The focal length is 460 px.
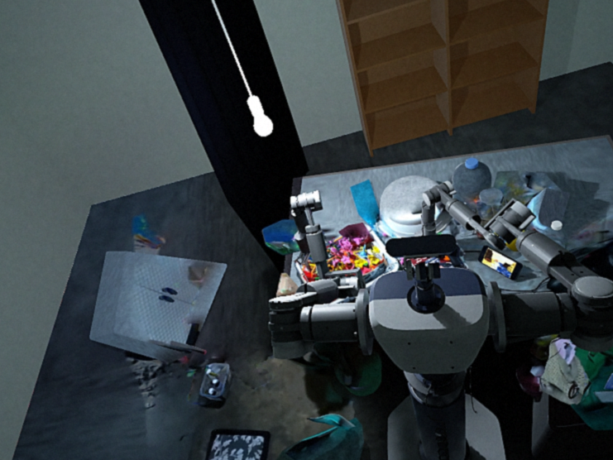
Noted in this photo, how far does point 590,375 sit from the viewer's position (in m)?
1.641

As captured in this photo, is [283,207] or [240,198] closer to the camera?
[240,198]

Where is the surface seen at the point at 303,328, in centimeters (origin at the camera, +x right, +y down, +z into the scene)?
(-0.9, 26.6, 125.2)

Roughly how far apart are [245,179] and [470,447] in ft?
5.108

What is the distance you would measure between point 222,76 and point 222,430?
174.7 centimetres

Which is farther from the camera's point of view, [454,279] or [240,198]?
[240,198]

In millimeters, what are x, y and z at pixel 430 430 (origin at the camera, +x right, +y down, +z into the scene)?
(435, 704, 1634)

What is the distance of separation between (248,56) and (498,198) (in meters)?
1.478

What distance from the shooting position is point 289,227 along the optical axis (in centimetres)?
222.3

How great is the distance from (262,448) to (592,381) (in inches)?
58.39

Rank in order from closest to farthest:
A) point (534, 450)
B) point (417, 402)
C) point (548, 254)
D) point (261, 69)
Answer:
1. point (548, 254)
2. point (417, 402)
3. point (534, 450)
4. point (261, 69)

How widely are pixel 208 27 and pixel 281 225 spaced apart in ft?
3.057

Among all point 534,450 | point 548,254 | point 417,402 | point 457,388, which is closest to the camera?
point 548,254

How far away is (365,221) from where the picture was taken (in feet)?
7.132

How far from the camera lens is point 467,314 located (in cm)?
108.1

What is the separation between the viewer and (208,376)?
255.2 centimetres

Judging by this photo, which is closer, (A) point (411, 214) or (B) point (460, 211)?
(B) point (460, 211)

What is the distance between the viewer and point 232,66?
2.181 meters

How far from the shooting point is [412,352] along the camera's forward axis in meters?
1.160

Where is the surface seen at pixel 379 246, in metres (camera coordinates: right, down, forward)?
(0.312, 0.073, 1.993)

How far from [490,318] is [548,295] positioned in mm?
148

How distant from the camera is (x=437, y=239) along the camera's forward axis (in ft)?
3.402

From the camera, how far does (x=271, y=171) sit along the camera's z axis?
2572 mm
